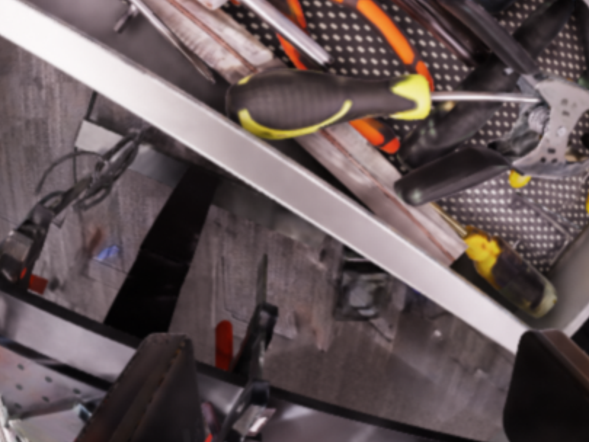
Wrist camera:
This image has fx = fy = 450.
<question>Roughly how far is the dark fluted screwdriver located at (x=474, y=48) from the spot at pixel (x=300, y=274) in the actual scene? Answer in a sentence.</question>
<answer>That's roughly 96.2 centimeters.</answer>
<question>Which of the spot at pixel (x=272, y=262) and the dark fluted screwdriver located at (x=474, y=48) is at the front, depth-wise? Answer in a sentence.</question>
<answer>It's the dark fluted screwdriver located at (x=474, y=48).</answer>
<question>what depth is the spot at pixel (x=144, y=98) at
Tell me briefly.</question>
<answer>17.1 centimeters from the camera.</answer>
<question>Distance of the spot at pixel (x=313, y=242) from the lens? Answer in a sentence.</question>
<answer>I'd estimate 104.5 centimeters.</answer>
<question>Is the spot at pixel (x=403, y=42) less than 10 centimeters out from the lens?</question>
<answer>No</answer>
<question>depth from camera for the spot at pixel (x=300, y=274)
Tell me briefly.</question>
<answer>Roughly 113.4 centimeters from the viewpoint.</answer>
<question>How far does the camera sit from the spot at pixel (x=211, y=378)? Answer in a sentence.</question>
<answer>It's 32.4 centimeters away.</answer>
